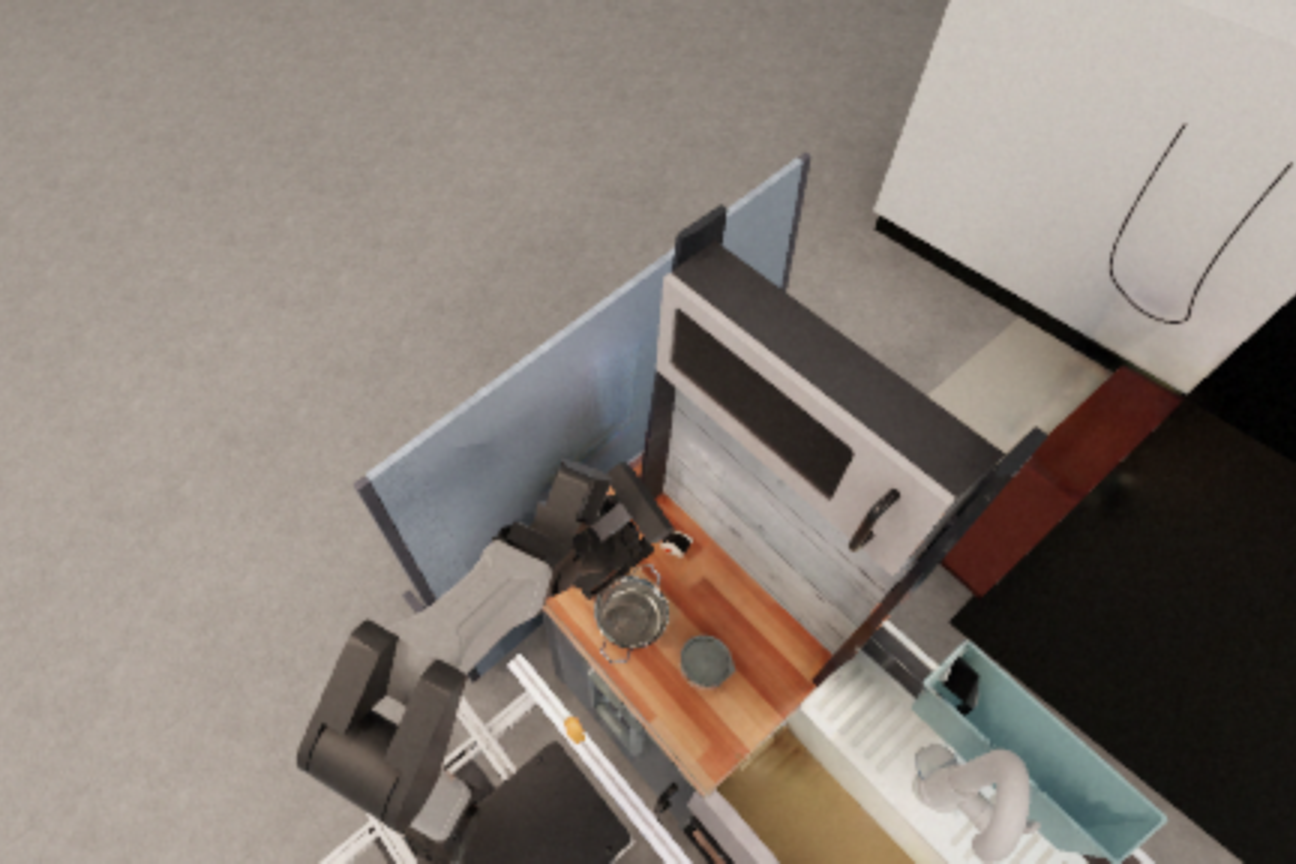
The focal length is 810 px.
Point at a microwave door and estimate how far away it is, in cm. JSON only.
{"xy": [907, 511], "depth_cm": 67.1}
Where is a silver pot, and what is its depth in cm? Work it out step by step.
Position in the image: (616, 610)
Edges: (603, 634), (662, 592)
Size in pixels = √((662 - 603)² + (634 - 592)²) = 72 px
Actual size ≈ 9.8 cm
Distance = focal length × actual size / size in pixels = 810 × 9.8 / 72 = 110.3 cm
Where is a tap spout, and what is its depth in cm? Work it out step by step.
Position in the image: (997, 838)
Edges: (983, 756), (1012, 851)
Size in pixels = √((1012 - 983)² + (851 - 756)²) = 99 px
Actual size ≈ 9.1 cm
Distance = focal length × actual size / size in pixels = 810 × 9.1 / 99 = 74.5 cm
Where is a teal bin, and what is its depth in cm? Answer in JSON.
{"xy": [1057, 796], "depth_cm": 87.0}
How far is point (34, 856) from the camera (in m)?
1.486
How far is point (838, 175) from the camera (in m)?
2.241
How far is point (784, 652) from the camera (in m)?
1.054
